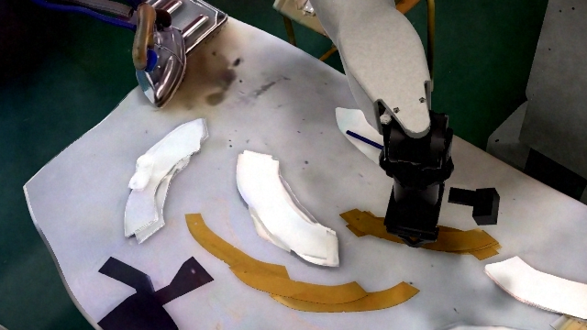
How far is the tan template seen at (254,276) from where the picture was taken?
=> 86.0 centimeters
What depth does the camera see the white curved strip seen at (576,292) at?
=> 76.3 centimeters
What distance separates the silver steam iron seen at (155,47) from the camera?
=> 114.4 centimeters
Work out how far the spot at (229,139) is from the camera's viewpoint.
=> 103.6 centimeters
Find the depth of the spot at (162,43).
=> 114.8 centimeters
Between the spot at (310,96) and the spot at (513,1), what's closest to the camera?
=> The spot at (310,96)
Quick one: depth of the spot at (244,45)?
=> 118.4 centimeters
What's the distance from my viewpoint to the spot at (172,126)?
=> 108.0 centimeters
